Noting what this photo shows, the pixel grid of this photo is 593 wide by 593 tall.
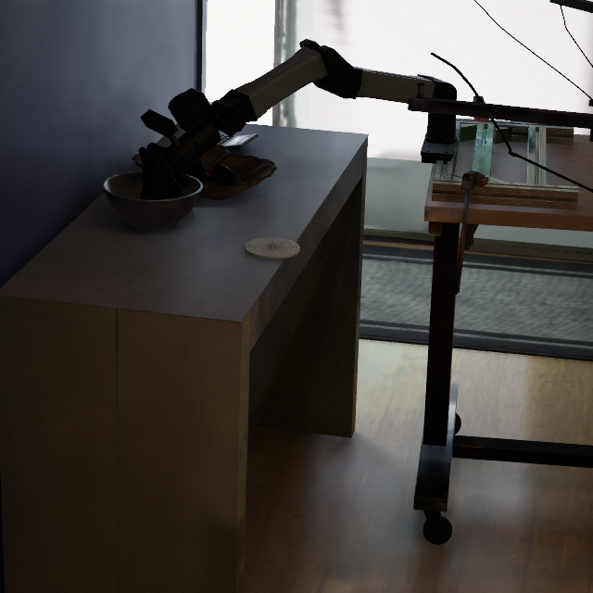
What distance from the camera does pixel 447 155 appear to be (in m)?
3.74

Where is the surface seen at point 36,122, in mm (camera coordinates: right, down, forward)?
(-477, -319, 3291)

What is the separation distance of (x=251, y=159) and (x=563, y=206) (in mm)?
663

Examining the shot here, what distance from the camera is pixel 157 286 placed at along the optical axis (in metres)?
3.19

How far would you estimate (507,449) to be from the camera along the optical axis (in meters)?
4.05

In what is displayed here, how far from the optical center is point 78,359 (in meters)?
3.14

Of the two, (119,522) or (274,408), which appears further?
(274,408)

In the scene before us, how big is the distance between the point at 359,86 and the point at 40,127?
0.68 meters

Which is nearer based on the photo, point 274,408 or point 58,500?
point 58,500

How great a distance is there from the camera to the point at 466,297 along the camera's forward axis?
5.25 meters

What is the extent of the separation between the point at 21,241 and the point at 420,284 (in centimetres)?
224.8

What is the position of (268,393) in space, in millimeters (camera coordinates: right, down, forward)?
(-69, 236, 4374)

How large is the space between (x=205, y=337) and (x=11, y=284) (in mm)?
375

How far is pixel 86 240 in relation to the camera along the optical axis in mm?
3403

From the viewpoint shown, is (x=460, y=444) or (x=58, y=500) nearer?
(x=58, y=500)

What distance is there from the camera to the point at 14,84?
314.9cm

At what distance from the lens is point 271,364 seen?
171.00 inches
